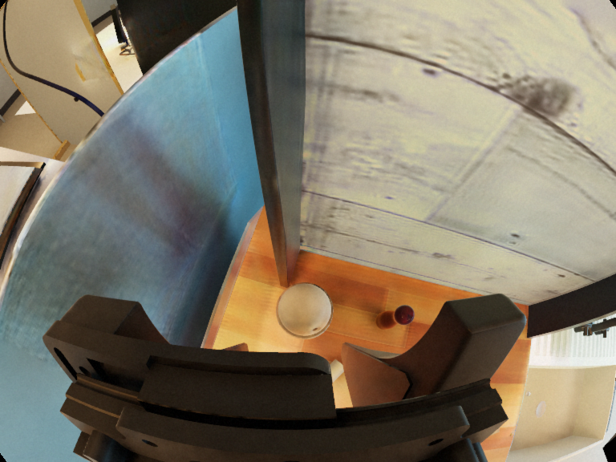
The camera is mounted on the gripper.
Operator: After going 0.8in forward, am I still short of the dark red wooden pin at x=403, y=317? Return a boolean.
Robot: true
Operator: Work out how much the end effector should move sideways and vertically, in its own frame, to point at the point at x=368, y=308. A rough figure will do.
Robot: The sideways and vertical offset from the gripper's axis to the point at x=368, y=308 is 3in to the right and 2in down.
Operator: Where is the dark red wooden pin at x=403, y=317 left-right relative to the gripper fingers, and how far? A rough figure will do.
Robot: Approximately 3in to the right.
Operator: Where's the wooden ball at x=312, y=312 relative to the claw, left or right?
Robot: Hmm, right.
